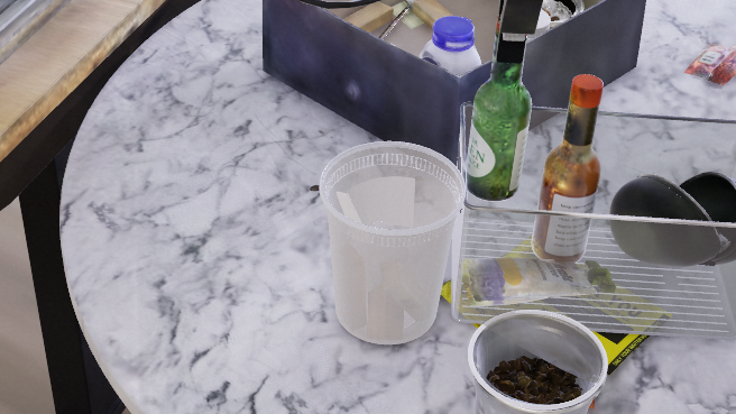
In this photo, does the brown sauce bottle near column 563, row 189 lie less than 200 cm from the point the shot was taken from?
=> Yes.
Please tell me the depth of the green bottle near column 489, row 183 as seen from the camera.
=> Around 112.5 cm.
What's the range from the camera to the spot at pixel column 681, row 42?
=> Around 148.1 cm.
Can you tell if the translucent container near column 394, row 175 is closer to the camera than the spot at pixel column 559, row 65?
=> Yes.
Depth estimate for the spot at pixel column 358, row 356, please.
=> Around 107.8 cm.
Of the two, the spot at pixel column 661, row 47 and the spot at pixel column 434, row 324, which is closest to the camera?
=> The spot at pixel column 434, row 324.
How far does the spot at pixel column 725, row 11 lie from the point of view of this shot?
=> Around 153.7 cm.
